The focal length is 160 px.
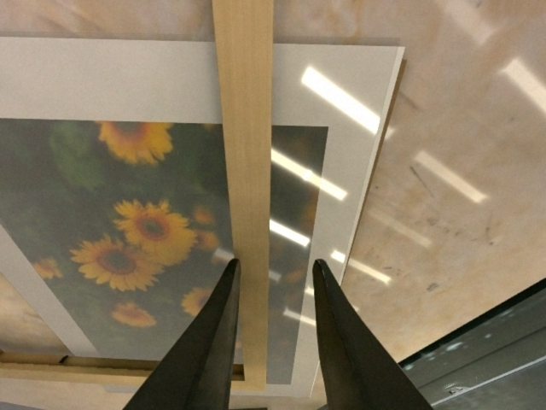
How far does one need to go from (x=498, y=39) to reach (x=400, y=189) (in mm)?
84

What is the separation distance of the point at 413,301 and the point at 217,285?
199 millimetres

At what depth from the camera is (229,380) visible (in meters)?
0.073

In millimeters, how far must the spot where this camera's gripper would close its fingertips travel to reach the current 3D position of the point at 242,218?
40

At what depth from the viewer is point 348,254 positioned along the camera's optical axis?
132 mm

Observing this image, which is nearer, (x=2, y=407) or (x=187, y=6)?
(x=187, y=6)

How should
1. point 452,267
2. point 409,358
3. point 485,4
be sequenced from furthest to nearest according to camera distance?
point 409,358 > point 452,267 > point 485,4

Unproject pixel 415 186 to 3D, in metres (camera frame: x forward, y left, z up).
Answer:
(0.114, -0.101, 0.013)

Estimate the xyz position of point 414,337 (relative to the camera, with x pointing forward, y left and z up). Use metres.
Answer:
(0.187, -0.165, -0.155)

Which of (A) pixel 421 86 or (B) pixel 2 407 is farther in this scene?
(B) pixel 2 407

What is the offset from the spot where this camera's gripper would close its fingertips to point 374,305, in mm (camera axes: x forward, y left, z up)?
(69, -104, -61)

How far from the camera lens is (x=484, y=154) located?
10.5 centimetres

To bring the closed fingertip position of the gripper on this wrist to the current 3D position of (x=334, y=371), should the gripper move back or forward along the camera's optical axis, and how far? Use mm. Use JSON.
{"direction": "back", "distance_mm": 37}

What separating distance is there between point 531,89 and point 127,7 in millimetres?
221

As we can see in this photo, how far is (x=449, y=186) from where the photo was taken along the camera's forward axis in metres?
0.114

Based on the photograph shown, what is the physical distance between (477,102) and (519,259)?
15.0cm

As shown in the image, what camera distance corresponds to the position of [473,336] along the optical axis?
18.0 centimetres

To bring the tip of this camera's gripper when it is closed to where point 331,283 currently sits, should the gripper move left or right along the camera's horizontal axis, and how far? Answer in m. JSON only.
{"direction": "right", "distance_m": 0.025}

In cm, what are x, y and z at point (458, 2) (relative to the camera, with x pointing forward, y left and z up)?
(7.7, -9.0, 9.7)

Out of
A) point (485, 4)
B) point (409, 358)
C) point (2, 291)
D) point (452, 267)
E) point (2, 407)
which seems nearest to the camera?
point (485, 4)

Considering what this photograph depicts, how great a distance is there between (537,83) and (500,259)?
0.135 metres

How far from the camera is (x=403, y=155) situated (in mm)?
106

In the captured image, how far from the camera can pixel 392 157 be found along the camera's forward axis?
4.20 inches

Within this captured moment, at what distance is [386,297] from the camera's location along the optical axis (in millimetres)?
161

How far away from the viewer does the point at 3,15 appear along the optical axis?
0.267ft

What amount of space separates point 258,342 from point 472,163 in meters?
0.215

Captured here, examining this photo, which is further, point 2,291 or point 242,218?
point 2,291
